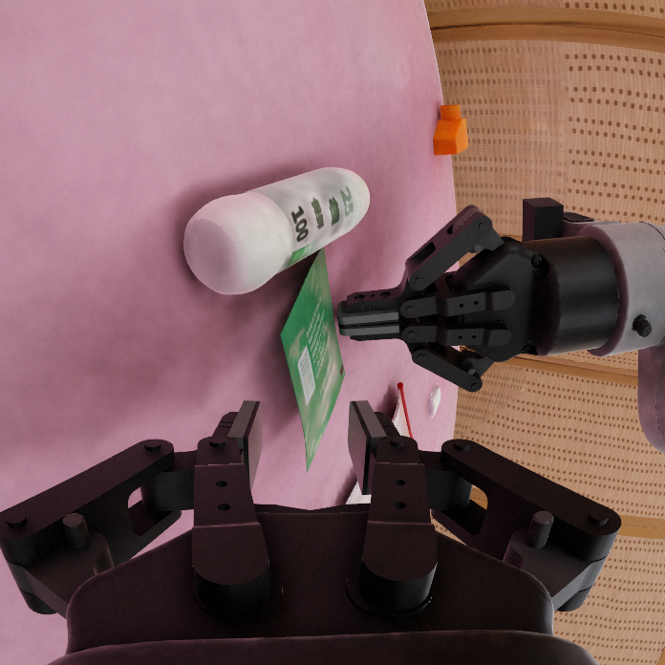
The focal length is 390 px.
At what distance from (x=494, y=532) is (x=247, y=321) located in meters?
0.138

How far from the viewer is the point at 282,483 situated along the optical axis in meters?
0.242

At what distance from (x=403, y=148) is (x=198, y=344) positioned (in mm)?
264

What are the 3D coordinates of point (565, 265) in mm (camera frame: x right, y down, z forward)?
(135, -34, 195)

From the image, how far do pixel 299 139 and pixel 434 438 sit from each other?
642 mm

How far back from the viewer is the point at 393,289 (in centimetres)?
23.8

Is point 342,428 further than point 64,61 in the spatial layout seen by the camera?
Yes

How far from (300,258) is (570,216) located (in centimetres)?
23.5

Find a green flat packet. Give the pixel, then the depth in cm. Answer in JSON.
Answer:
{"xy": [304, 353], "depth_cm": 18.5}

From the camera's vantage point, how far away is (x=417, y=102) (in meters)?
0.335

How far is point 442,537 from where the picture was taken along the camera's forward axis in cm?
7.0

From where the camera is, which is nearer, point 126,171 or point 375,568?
point 375,568

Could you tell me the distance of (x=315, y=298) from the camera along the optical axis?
206 mm

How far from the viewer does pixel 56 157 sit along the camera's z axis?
8.5 centimetres

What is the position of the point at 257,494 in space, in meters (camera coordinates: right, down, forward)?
(-0.043, 0.099, 0.219)

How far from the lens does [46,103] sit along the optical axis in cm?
7.6

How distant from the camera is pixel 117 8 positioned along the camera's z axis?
0.082 m

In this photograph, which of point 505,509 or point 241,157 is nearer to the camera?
point 505,509
